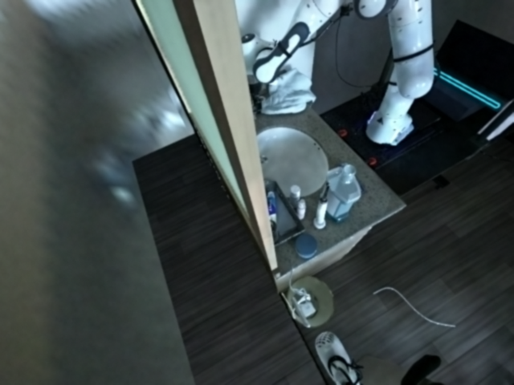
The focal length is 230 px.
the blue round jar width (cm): 7.3
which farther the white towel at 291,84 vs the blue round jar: white towel
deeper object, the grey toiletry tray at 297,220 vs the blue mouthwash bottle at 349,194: grey toiletry tray
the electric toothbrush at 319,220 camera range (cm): 83.4
